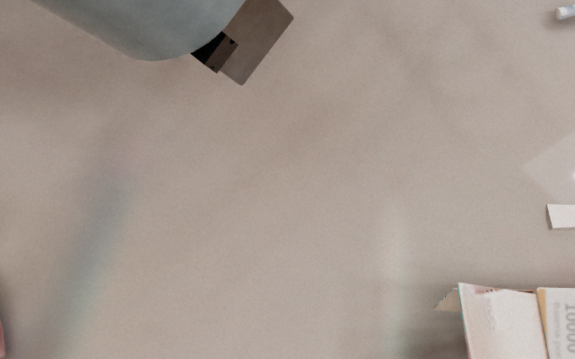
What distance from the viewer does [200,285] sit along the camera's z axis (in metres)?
0.34

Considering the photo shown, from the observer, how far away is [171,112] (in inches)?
15.70

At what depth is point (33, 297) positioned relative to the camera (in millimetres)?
340

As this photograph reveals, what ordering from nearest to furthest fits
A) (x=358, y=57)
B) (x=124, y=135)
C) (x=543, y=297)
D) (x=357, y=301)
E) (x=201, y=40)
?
(x=201, y=40) < (x=543, y=297) < (x=357, y=301) < (x=124, y=135) < (x=358, y=57)

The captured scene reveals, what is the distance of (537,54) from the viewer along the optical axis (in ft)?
1.40

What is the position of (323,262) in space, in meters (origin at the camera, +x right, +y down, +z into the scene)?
(0.016, 0.038, 0.352)

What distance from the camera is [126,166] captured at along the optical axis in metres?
0.38

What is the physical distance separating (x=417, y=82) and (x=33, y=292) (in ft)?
0.73

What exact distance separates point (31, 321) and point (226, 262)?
0.09 m

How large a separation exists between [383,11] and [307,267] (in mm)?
174

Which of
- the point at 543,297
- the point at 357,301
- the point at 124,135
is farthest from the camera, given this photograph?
the point at 124,135

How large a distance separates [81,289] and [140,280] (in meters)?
0.03

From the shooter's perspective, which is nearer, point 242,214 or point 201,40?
point 201,40

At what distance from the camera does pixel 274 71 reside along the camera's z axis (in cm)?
41.6

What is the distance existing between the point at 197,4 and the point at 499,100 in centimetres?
30.6

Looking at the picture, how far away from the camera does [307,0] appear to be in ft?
1.47

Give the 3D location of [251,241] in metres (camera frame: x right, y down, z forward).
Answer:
(-0.017, 0.029, 0.357)

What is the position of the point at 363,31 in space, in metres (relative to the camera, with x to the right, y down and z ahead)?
(0.044, -0.086, 0.434)

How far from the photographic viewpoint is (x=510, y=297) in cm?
30.5

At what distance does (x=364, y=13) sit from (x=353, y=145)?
9.7cm

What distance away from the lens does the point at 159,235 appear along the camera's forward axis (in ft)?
1.18

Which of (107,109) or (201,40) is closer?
(201,40)
